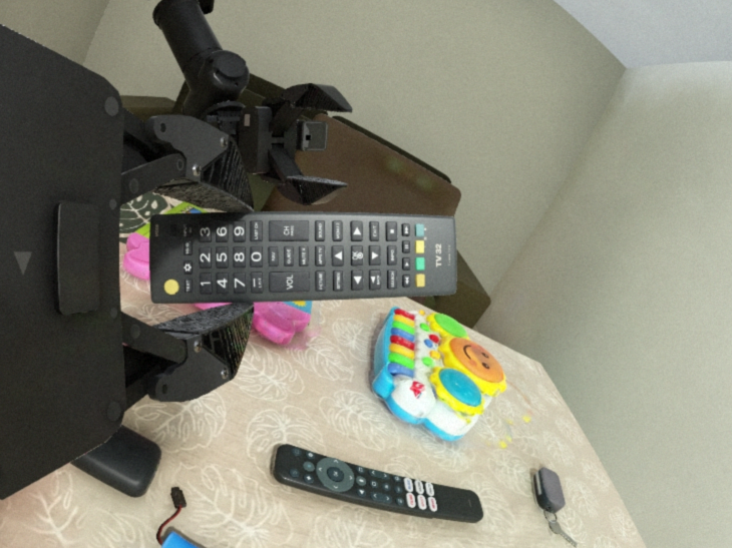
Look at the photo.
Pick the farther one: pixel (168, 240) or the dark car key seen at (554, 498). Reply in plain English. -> Between pixel (168, 240) and the dark car key seen at (554, 498), the more distant from the lens is the dark car key seen at (554, 498).
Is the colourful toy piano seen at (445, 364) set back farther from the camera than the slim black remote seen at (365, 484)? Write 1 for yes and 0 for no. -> 1
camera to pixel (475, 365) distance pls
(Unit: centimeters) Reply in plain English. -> Looking through the camera, pixel (475, 365) is about 46.3 centimeters away.
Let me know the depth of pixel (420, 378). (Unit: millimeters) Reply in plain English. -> The estimated depth of pixel (420, 378) from the camera is 415 millimeters.
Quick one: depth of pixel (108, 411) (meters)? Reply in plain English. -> From the lens, pixel (108, 411) is about 0.063 meters away.
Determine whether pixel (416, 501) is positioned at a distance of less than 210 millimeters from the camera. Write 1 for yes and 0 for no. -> 0
